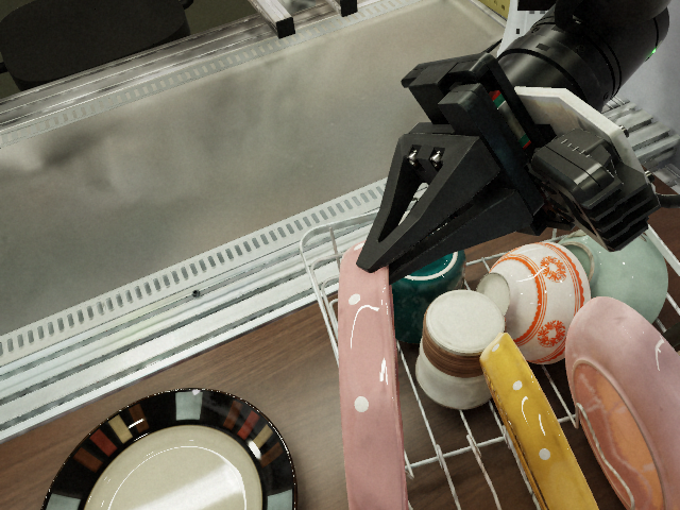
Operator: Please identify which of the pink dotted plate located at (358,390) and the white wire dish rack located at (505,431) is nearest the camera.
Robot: pink dotted plate
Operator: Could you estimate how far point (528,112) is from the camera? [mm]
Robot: 293
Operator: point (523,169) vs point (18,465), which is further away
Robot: point (18,465)
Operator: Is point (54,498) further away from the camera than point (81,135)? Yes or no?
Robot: no
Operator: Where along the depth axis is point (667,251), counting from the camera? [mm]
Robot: 543
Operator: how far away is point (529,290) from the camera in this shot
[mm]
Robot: 544
